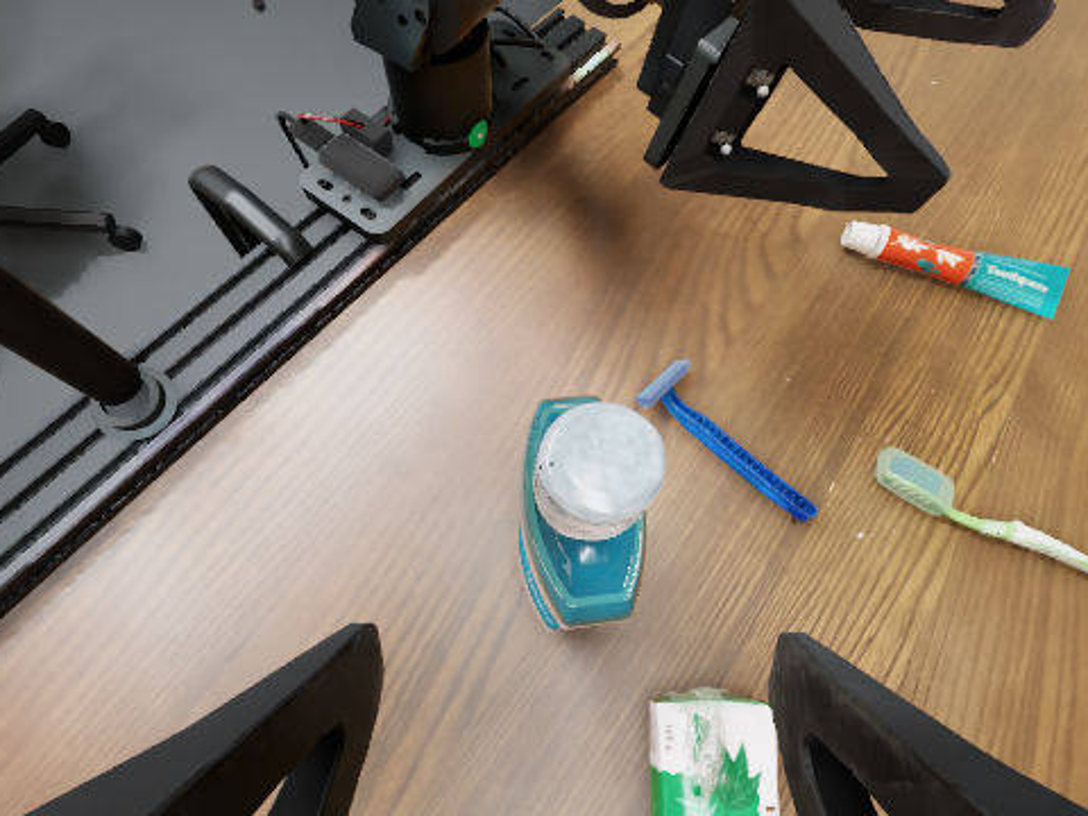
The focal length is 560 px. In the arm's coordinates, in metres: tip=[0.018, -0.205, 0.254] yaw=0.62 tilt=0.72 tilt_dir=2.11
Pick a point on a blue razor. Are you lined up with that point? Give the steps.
Blue razor: at (808, 508)
Spot straight below the gripper: (535, 646)
Error right in the image ≈ 0.146 m
Error up in the image ≈ 0.072 m
Image right, in the arm's axes = (cos(yaw), sin(yaw)) = (cos(0.62), sin(0.62)) = (0.814, 0.581)
Image up, in the arm's axes = (-sin(yaw), cos(yaw)) = (-0.581, 0.814)
Move = error right × image right + error up × image up = 0.146 × (0.814, 0.581) + 0.072 × (-0.581, 0.814) = (0.077, 0.143) m
New position = tip + move = (0.018, -0.205) + (0.077, 0.143) = (0.095, -0.062) m
Distance to move = √(0.077² + 0.143²) = 0.162 m
Lined up (within 0.02 m)? 0.162 ≥ 0.02, so no
